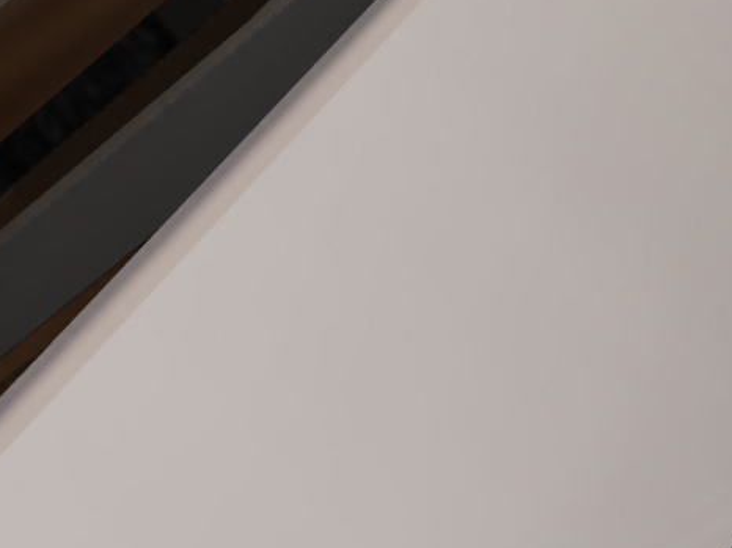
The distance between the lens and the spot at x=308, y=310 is 12.7 in.
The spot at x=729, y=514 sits 13.4 in from the camera.
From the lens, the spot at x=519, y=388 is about 13.1 in away.
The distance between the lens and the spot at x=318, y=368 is 12.6 in.
